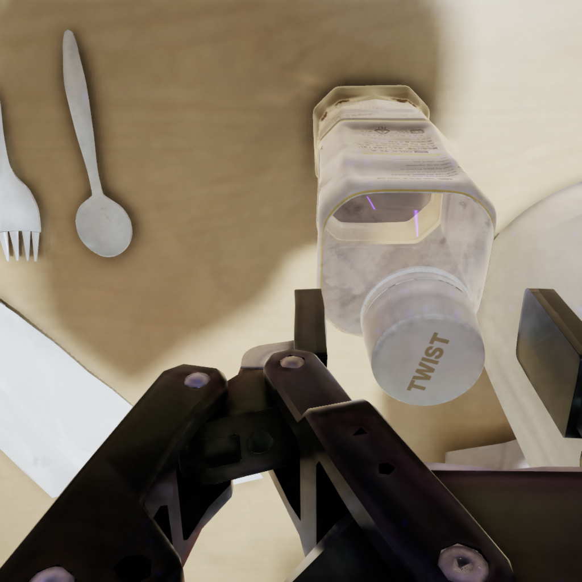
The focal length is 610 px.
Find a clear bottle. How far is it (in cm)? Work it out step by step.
Location: (395, 159)
Opposite edges: (316, 212), (495, 209)
Size in the image = √((495 - 316)² + (212 - 209)²) = 179 px
True size ≈ 5.7 cm
Depth = focal length × true size / size in the image = 610 × 5.7 / 179 = 19.4 cm
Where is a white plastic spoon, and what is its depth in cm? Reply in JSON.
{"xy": [104, 215], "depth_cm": 37.3}
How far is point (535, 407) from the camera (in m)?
0.280
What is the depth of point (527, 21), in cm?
31.4
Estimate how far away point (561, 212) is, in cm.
33.6
